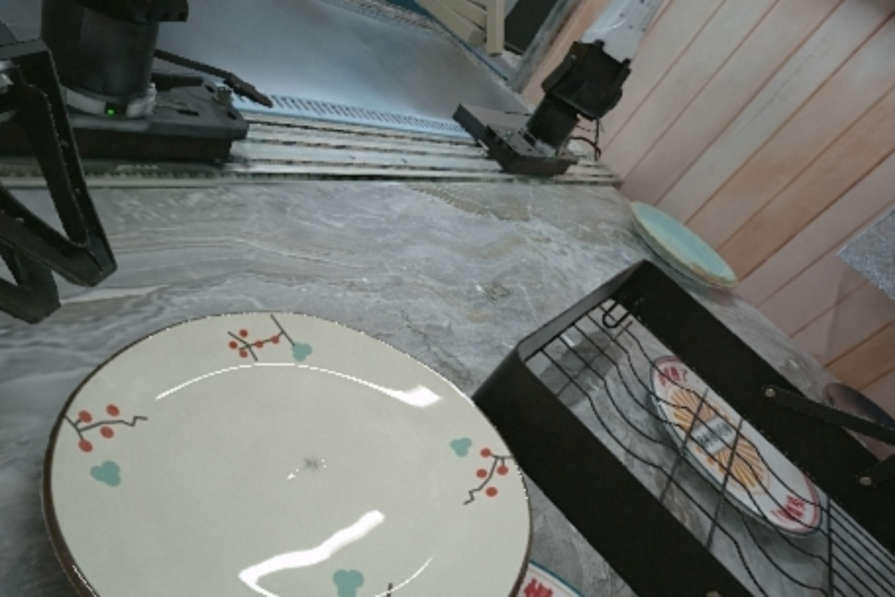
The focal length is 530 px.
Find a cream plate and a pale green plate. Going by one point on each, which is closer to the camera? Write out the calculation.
Cream plate: pixel (283, 582), depth ≈ 18.9 cm
Pale green plate: pixel (682, 246), depth ≈ 86.4 cm
Depths: 18.9 < 86.4
Answer: cream plate
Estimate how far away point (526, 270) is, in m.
0.539
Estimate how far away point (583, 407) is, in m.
0.416
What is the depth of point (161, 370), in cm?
24.7
